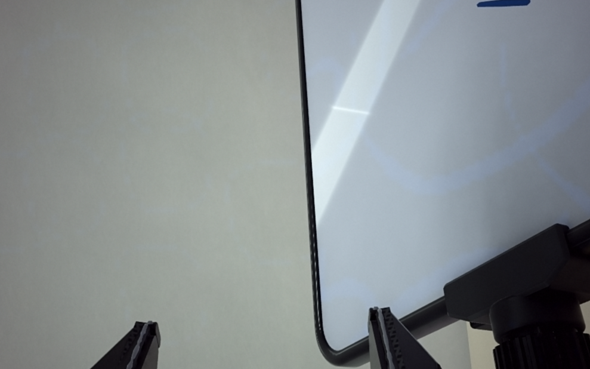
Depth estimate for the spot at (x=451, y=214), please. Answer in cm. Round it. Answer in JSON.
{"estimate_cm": 14}
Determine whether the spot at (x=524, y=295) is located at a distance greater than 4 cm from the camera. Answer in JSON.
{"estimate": true}
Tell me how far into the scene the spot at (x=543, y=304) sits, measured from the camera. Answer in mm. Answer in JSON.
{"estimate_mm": 110}
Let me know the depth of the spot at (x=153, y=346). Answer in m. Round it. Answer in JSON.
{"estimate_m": 0.11}
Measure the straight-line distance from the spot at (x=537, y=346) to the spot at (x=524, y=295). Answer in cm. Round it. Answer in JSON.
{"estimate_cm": 1}
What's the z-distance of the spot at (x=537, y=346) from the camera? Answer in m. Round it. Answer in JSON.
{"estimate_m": 0.11}
